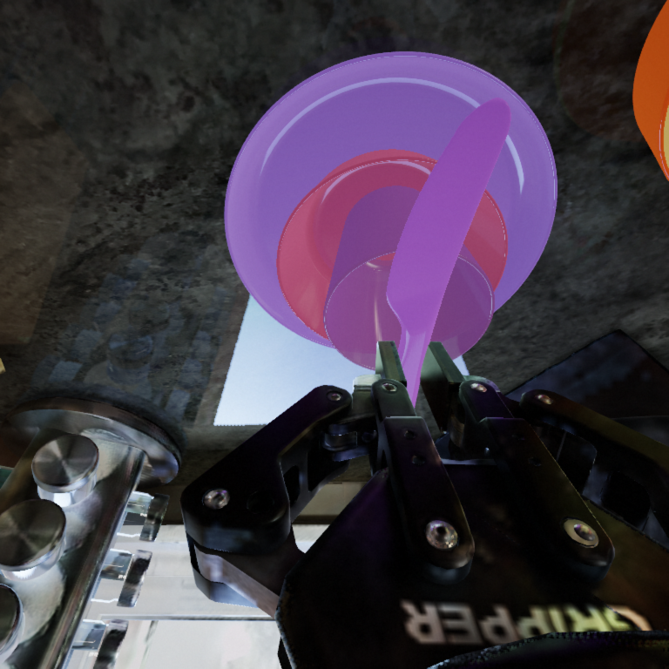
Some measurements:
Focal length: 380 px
The purple knife at (434,218) has a depth from the camera of 0.12 meters.
The point at (282,613) has a depth from the camera of 0.06 meters.
The point at (92,527) has a depth from the camera of 0.33 meters.
The point at (380,368) has a depth from the camera of 0.15 meters.
The point at (573,530) has a depth from the camera of 0.07 meters.
The point at (110,442) has a depth from the camera of 0.38 meters.
